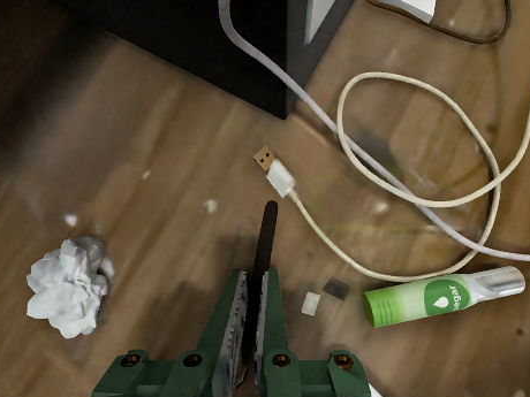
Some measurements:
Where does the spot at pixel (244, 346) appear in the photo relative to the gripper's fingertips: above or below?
below

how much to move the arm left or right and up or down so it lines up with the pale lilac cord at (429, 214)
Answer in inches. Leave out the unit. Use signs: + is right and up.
(3.8, 1.6)

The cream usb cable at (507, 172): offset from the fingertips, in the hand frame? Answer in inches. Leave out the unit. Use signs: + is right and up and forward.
(5.2, 2.5, 0.4)

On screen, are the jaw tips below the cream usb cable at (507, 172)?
yes

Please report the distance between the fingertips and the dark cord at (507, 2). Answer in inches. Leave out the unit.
9.7

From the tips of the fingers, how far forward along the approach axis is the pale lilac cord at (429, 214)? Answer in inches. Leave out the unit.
0.5

